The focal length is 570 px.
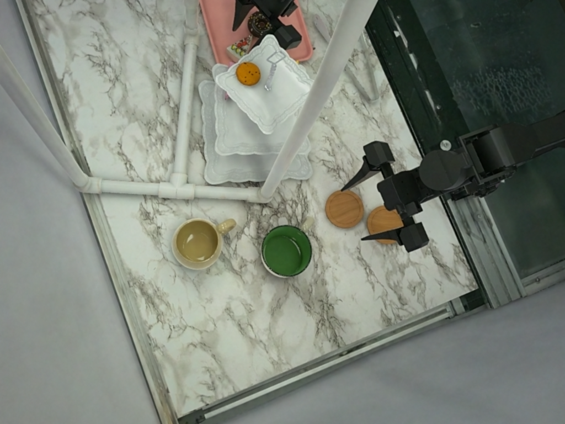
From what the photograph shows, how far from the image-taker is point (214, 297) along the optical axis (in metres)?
1.18

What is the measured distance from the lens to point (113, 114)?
1.23 metres

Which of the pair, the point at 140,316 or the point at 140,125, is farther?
the point at 140,125

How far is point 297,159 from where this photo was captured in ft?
4.11

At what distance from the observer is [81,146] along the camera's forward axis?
1.21m

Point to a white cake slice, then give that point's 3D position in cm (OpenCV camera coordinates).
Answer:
(237,52), at (-10.0, -35.3, 125.2)

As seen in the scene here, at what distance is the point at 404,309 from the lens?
4.059 ft

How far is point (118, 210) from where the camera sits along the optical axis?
1190 mm

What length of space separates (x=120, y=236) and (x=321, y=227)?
43.1cm

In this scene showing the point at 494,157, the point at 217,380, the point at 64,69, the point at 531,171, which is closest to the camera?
the point at 494,157

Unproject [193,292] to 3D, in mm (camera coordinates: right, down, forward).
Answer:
(-186, 168, 1180)

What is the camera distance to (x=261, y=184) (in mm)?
1245

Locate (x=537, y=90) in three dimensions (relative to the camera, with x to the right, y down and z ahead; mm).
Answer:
(627, -299, 1392)

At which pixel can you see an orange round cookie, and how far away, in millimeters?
(252,76), 998 millimeters

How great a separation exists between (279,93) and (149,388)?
0.67 metres

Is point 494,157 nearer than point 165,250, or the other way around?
point 494,157

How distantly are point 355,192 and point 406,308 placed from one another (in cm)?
27.8

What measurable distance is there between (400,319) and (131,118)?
732mm

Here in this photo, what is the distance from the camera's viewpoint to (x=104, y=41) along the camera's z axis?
49.43 inches

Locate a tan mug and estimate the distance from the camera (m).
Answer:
(187, 244), 1.193 m
